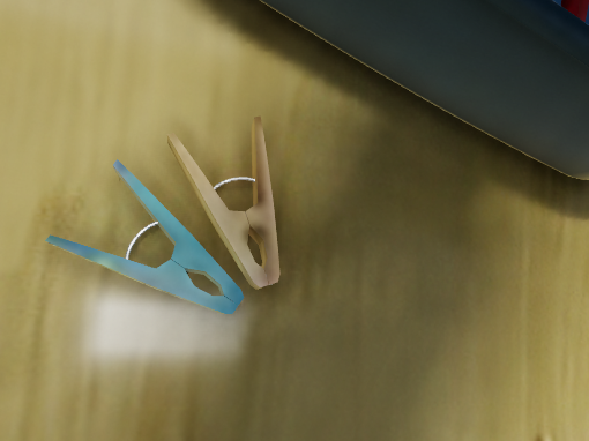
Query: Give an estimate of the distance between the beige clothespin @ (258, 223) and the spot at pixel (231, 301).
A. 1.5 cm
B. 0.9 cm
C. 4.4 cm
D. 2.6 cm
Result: D
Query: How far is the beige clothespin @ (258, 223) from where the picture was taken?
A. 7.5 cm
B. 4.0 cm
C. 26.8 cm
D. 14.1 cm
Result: D
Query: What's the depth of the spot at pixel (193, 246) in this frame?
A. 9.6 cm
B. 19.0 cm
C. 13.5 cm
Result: C
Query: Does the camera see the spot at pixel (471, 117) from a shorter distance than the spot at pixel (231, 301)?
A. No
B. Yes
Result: A
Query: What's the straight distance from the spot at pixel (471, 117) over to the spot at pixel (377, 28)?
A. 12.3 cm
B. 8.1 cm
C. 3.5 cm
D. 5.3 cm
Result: D
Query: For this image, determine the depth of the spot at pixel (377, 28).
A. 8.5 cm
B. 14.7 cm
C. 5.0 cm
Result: B
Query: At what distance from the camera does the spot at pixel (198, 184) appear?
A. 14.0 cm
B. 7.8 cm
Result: A
